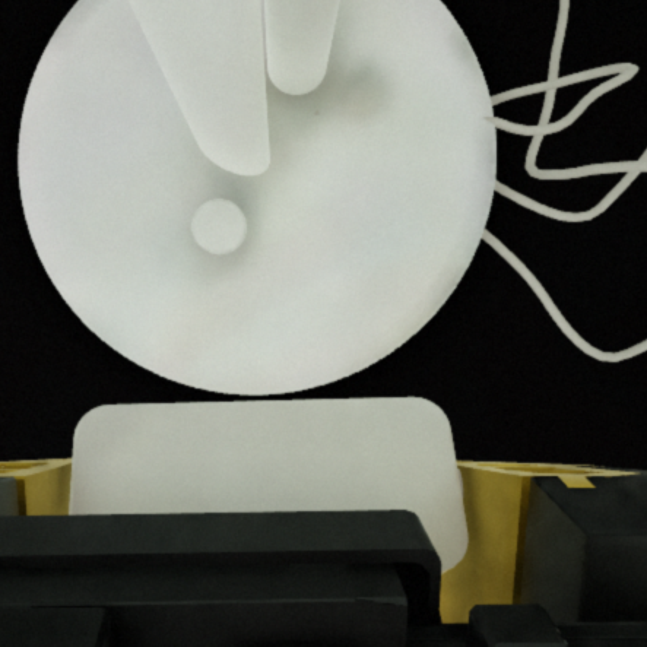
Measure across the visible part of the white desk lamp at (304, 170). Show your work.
Actual size ≈ 15.0 cm
Endpoints: (19, 170), (496, 170)
Size in the image = 496 − 19 = 477 px
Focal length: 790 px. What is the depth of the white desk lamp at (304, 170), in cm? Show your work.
Depth = focal length × actual size ÷ size in the image = 790 × 15.0 ÷ 477 = 24.8 cm
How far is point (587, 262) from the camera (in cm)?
25.8
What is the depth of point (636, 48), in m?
0.258
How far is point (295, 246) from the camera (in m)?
0.248
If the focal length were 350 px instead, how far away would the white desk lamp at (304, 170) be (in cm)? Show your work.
Depth = focal length × actual size ÷ size in the image = 350 × 15.0 ÷ 477 = 11.0 cm
